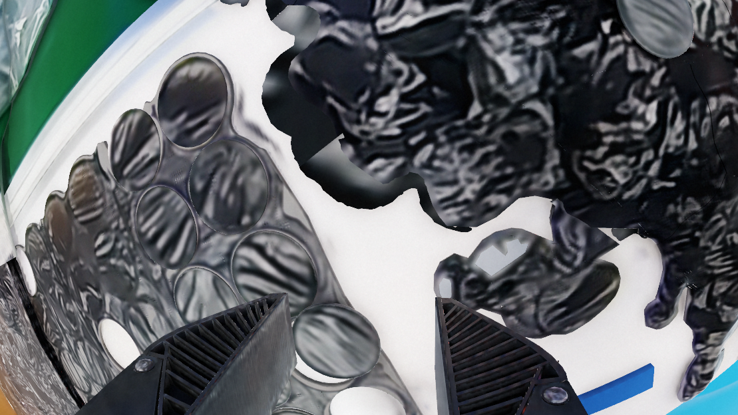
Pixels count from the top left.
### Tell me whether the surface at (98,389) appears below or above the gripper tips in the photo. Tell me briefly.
The surface at (98,389) appears below the gripper tips in the photo.

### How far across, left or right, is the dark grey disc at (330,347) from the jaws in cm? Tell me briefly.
Something like 2.6cm left.

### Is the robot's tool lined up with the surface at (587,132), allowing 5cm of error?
no

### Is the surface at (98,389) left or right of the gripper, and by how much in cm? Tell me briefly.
It comes to 21.8cm left.

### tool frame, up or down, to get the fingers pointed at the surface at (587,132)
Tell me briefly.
Move the gripper up.

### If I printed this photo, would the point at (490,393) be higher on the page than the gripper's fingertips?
No.

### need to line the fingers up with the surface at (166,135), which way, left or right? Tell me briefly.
Left, no doubt.

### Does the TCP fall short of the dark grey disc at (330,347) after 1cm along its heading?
yes

